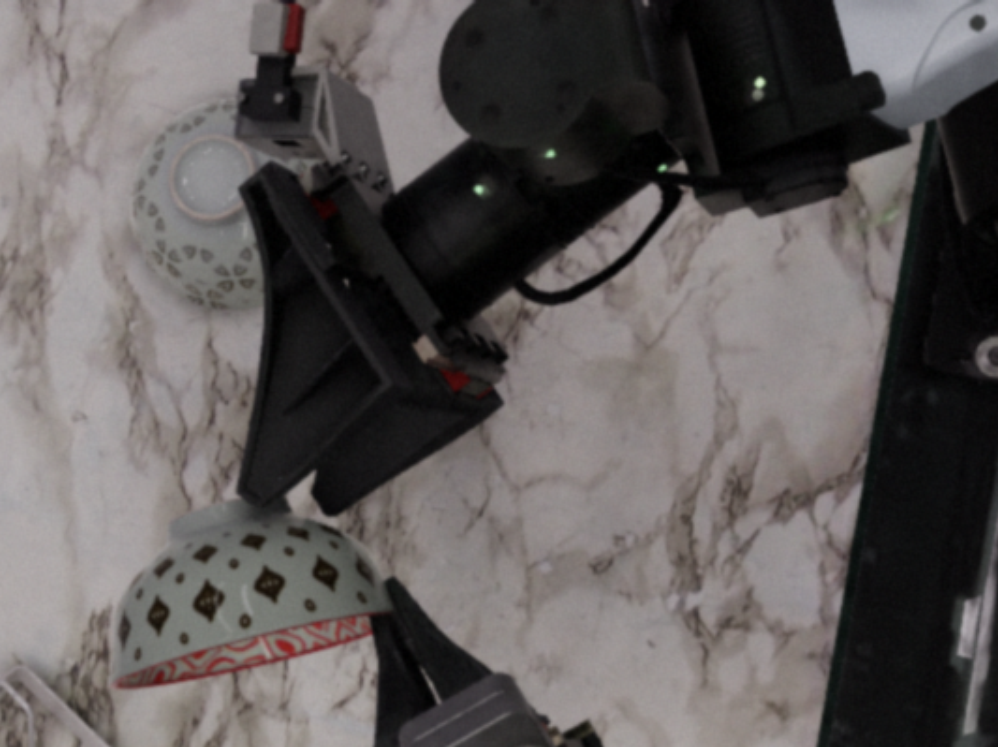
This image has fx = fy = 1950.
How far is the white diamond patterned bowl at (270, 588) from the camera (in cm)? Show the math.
Actual span ≈ 9.9 cm
Edges: (114, 615), (368, 551)
Apparent span = √((368 - 114)² + (615 - 551)²) = 262 px
Distance from the camera = focal length · actual span / apparent span = 1950 · 9.9 / 262 = 73.7 cm
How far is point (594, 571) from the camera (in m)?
1.012
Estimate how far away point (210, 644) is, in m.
0.702
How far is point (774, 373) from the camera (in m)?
1.018
